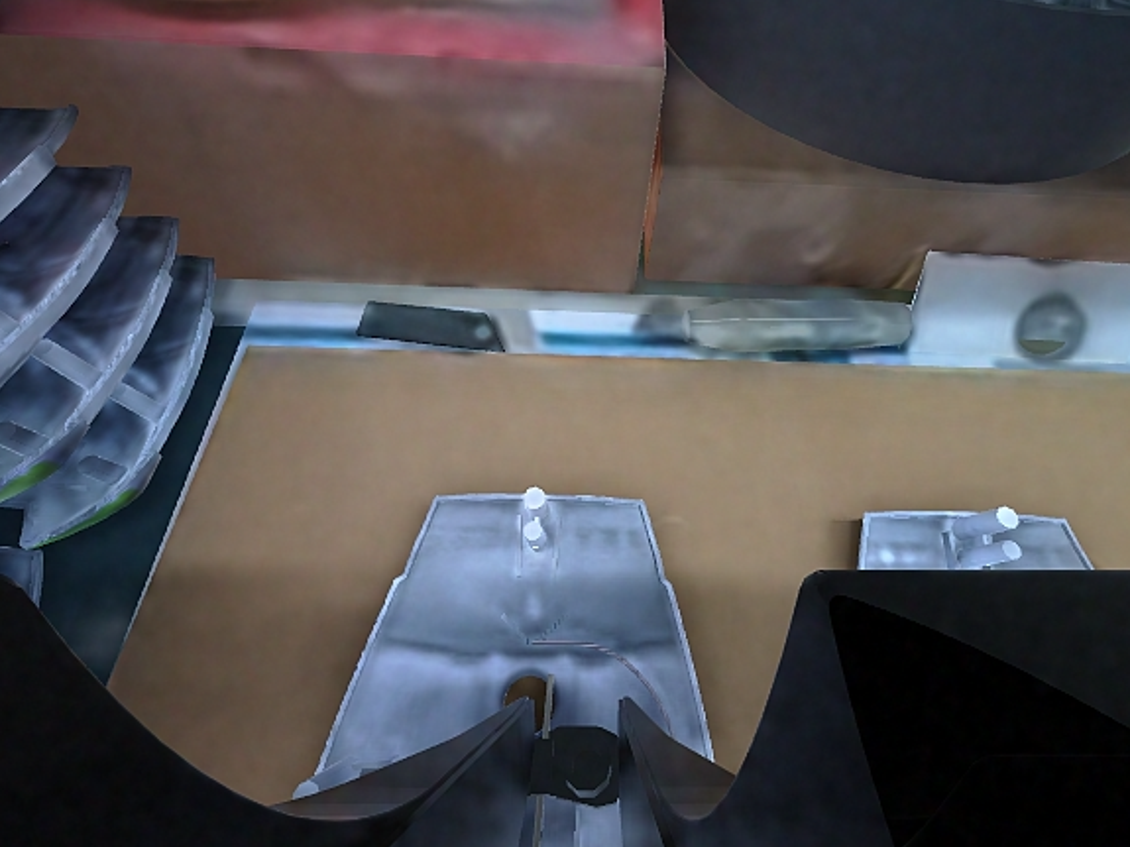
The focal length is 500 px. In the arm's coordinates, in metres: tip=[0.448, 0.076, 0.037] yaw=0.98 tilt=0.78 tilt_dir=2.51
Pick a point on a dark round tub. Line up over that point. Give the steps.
Dark round tub: pixel (1081, 71)
Going straight down, the gripper lands at: (574, 700)
Gap right in the picture ≈ 0.134 m
Gap up in the picture ≈ 0.154 m
Picture right, in the arm's axes = (cos(yaw), sin(yaw)) = (cos(0.98), sin(0.98)) = (0.557, 0.830)
Picture up, in the arm's axes = (-sin(yaw), cos(yaw)) = (-0.830, 0.557)
Move = gap right × picture right + gap up × picture up = 0.134 × (0.557, 0.830) + 0.154 × (-0.830, 0.557) = (-0.053, 0.197) m
Target = tip + move = (0.448, 0.076) + (-0.053, 0.197) = (0.395, 0.273) m
Distance to move = √((-0.053)² + 0.197²) = 0.204 m
Lined up to begin with (within 0.02 m)? 0.204 ≥ 0.02, so no
